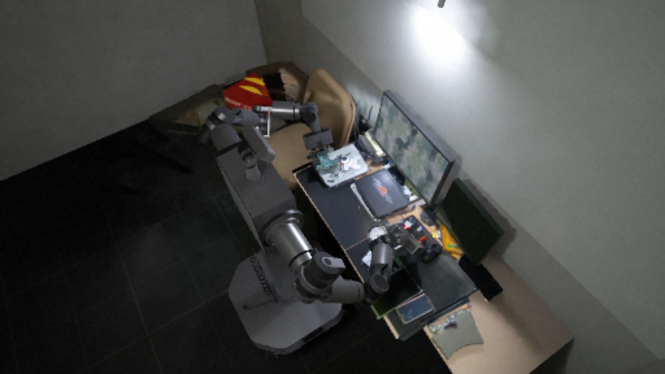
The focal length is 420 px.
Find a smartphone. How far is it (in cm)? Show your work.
Location: (407, 312)
Opposite edges: (400, 316), (429, 300)
Span in the image = √((429 − 400)² + (316 − 300)²) = 33 px
Real span ≈ 15.4 cm
Depth = focal length × real span ÷ span in the image = 420 × 15.4 ÷ 33 = 196.0 cm
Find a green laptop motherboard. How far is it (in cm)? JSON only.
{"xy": [334, 162], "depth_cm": 224.7}
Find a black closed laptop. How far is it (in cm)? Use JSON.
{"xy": [376, 188], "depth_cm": 220.7}
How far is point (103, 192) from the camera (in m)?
3.24
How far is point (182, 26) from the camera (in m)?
3.27
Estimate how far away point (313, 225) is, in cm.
300.2
